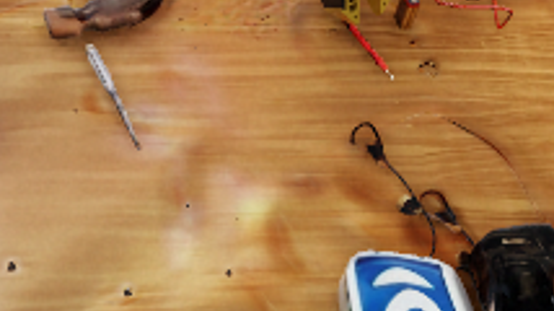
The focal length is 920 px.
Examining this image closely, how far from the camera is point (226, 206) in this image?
3.100 feet

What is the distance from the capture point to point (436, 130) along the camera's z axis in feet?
3.403

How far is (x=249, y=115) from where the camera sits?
3.326 feet

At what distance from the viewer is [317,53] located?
1078mm

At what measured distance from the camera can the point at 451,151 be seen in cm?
102.5

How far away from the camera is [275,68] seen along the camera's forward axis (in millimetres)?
1056

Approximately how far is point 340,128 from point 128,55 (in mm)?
253

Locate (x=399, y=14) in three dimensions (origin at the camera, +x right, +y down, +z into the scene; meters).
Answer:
(0.149, -0.171, 1.108)

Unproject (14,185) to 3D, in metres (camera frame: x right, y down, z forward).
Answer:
(-0.263, 0.029, 0.925)

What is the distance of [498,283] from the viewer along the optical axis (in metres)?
0.895

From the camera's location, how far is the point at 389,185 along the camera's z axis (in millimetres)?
987

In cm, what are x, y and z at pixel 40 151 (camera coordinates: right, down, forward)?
(-24.4, -0.4, 95.1)

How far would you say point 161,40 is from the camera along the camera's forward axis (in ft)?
3.468

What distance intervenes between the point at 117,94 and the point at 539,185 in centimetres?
47.3
